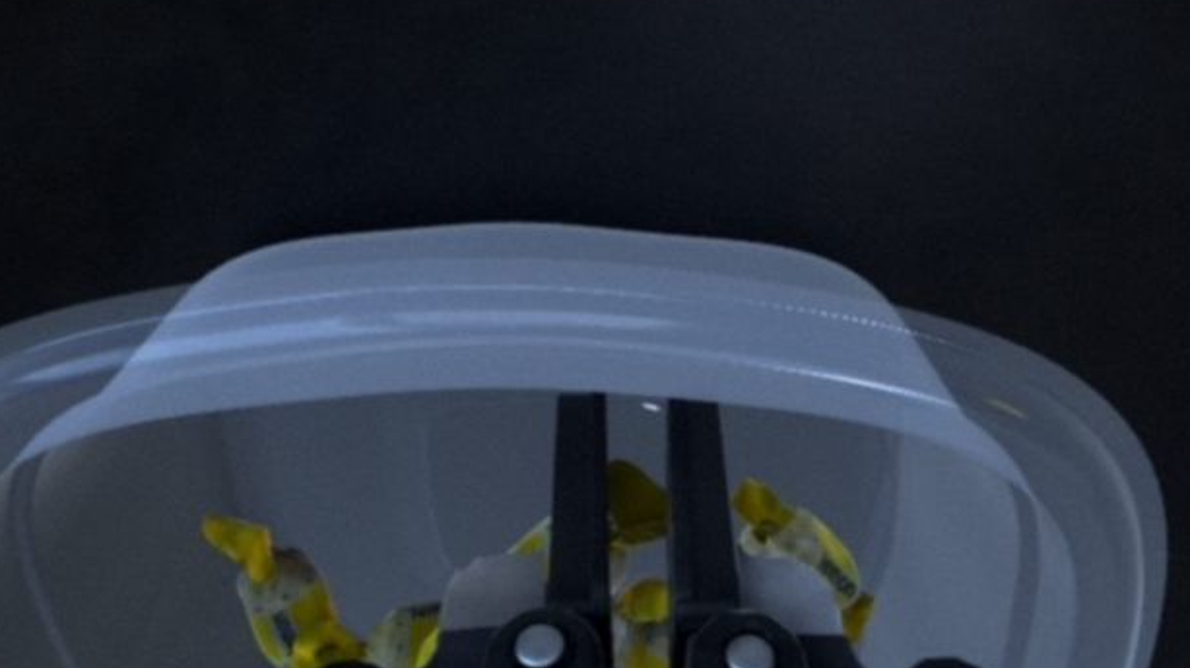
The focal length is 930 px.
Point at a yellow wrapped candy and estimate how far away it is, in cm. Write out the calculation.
Position in the image: (266, 575)
Opposite edges: (246, 609), (326, 583)
Apparent size = sqrt((326 - 246)**2 + (609 - 583)**2) = 84 px
True size ~ 1.6 cm
Depth = focal length * true size / apparent size = 930 * 1.6 / 84 = 17.7 cm
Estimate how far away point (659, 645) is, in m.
0.196
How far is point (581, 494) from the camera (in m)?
0.115
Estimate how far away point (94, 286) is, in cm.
16.2
